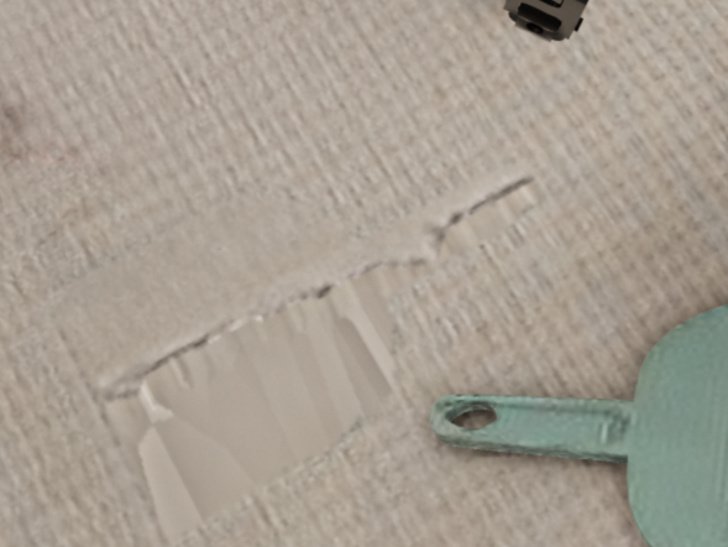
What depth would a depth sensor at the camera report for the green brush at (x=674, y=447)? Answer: 0.826 meters
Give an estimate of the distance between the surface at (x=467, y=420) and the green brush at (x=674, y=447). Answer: 0.082 meters
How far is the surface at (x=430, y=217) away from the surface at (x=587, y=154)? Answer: 0.068 meters
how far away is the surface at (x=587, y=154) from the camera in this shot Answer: 0.905 meters
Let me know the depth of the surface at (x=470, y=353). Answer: 0.873 meters
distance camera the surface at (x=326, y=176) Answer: 0.925 meters
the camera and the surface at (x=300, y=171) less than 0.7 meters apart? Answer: no
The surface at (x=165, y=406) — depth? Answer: 0.888 meters
